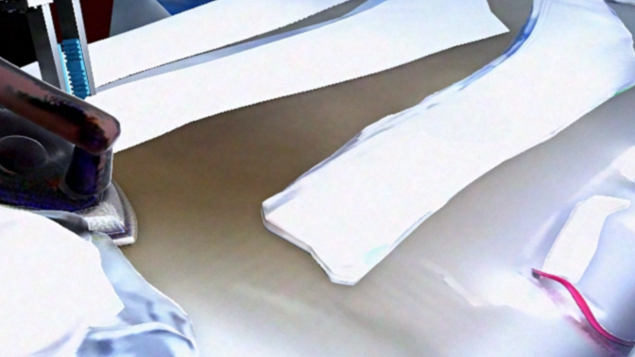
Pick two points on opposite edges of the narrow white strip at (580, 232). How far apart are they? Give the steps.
True size ≈ 3.2 cm
Opposite edges: (566, 222), (597, 243)
Size in the image = √((597 − 566)² + (243 − 222)²) = 37 px
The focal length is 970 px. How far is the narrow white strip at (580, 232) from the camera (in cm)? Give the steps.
Distance = focal length × true size ÷ size in the image = 970 × 3.2 ÷ 37 = 83.9 cm
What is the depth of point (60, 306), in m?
0.608
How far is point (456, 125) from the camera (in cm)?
96.2
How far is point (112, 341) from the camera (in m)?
0.603
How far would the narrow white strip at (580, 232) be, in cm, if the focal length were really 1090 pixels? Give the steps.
Distance = focal length × true size ÷ size in the image = 1090 × 3.2 ÷ 37 = 94.3 cm
